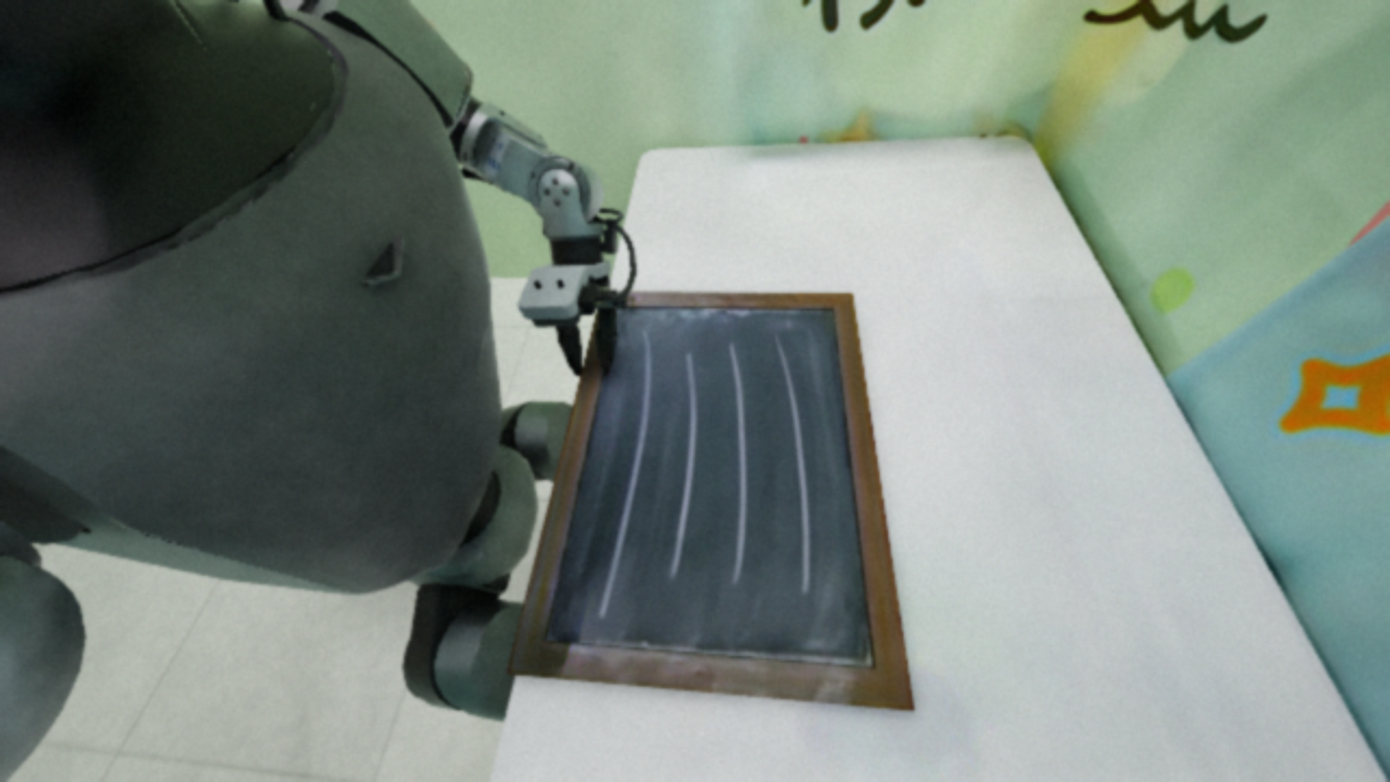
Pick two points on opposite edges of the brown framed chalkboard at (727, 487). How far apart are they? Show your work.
Real size: about 39.1 cm
Endpoints: (709, 692), (746, 293)
Size in pixels = sqrt((746 - 709)^2 + (692 - 293)^2) = 401 px
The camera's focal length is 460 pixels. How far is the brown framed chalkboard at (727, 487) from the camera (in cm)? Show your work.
Distance = focal length * real size / size in pixels = 460 * 39.1 / 401 = 44.9 cm
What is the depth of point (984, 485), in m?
0.406
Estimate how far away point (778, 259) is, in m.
0.580
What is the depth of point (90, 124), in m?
0.114
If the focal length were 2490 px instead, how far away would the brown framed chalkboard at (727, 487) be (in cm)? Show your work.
Distance = focal length * real size / size in pixels = 2490 * 39.1 / 401 = 242.8 cm
